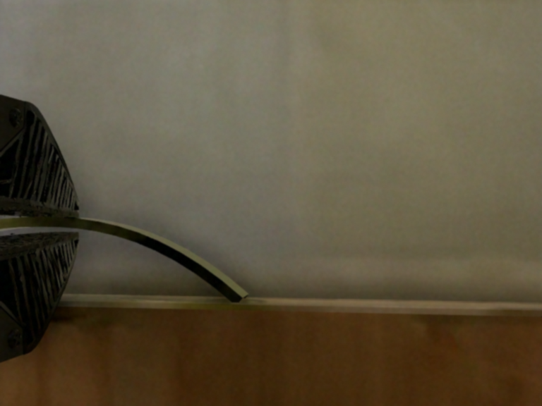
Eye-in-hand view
- camera-to-spot at column 528, row 8 distance (m): 0.192
- the spot at column 97, row 355 distance from viewpoint (m): 0.176
- farther from camera (the spot at column 509, row 219 vs the spot at column 396, row 322): spot at column 509, row 219
